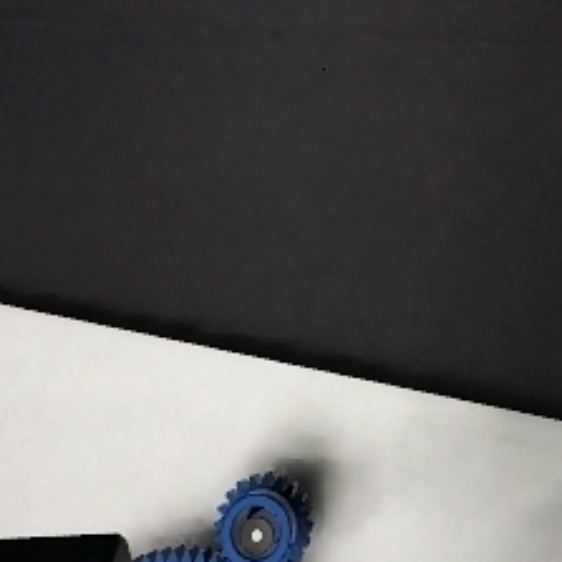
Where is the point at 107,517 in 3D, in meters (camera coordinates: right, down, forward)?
(-0.042, 0.056, 0.203)

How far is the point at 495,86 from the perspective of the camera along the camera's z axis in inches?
8.63

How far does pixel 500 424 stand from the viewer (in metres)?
0.20

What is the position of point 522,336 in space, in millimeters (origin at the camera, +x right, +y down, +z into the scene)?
(65, 14, 206)

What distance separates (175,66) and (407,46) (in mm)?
72

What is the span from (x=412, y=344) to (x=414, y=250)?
0.03 meters

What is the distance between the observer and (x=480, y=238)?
0.695ft

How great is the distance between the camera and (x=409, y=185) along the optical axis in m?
0.22

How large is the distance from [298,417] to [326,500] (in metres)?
0.02

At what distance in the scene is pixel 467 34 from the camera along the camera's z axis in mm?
223

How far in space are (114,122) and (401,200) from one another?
0.293 feet

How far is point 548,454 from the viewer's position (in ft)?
0.64

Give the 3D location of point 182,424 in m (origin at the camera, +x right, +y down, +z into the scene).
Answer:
(-0.024, 0.035, 0.205)

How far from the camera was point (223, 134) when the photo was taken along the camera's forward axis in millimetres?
226

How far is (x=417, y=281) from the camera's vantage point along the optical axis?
8.34 inches

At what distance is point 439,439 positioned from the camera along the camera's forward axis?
197 millimetres
